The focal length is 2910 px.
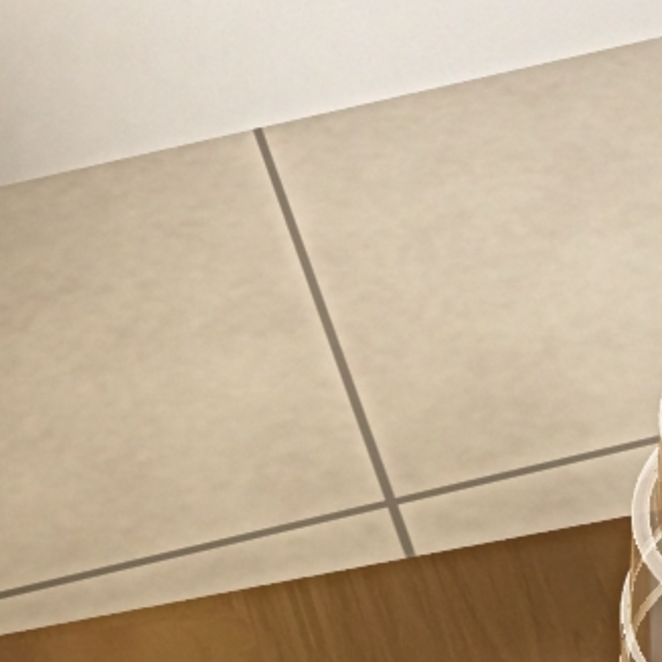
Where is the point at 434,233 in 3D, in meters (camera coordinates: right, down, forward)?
(0.059, -0.056, 1.676)

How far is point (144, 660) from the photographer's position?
0.40m

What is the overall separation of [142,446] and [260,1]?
12.14 inches

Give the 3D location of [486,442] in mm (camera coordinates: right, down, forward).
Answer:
(82, 59, 1533)

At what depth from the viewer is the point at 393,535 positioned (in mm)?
1487

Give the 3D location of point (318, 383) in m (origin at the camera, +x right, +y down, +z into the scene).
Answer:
(-0.007, 0.029, 1.586)

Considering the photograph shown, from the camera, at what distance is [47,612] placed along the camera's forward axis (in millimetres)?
1473

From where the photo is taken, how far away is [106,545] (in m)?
1.51

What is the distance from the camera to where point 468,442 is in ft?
5.04

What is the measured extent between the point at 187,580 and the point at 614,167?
0.40 m

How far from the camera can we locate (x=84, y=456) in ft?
5.12

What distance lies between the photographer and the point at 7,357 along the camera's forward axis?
5.362ft

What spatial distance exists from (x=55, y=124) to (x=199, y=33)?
4.06 inches

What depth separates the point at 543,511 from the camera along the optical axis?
1488mm

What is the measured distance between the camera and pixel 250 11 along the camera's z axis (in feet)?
5.66
